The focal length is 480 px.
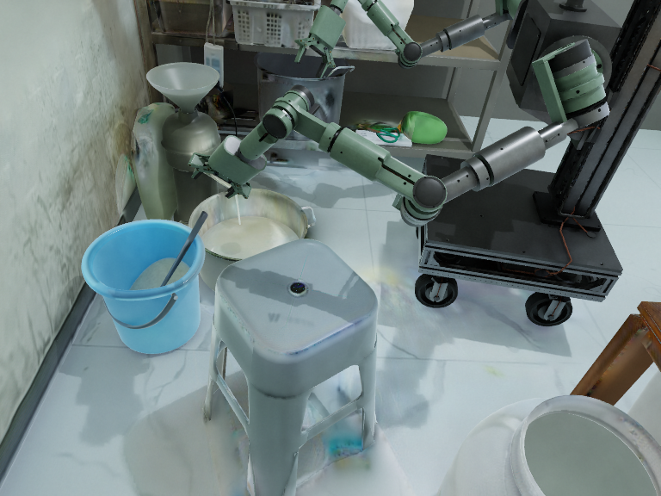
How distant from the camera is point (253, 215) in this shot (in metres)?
1.910

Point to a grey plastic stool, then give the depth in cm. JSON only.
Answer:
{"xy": [283, 304], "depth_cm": 99.1}

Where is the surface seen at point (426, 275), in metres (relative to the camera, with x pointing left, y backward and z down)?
(-0.331, -1.648, 0.093)

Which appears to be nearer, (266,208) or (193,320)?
(193,320)

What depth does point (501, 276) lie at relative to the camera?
148.0 cm

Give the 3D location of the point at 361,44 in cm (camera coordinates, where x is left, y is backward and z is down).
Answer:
(-13.0, -197.2, -83.9)

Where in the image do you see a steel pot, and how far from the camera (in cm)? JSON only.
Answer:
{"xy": [262, 198], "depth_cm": 185.6}

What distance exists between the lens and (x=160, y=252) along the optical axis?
1550 mm

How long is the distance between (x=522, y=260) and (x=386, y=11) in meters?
0.905

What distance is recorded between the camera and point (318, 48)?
1.528m

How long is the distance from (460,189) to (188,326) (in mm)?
958

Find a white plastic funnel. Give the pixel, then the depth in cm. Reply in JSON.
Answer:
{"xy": [180, 78], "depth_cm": 168.9}

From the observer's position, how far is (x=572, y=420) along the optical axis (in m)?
1.016

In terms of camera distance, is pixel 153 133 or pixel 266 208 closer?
pixel 153 133

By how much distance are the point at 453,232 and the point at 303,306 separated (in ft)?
2.177

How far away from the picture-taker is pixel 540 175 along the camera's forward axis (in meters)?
1.782

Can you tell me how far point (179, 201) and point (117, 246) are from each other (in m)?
0.450

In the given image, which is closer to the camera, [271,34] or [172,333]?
[172,333]

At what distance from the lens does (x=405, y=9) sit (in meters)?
1.873

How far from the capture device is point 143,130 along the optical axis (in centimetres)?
165.2
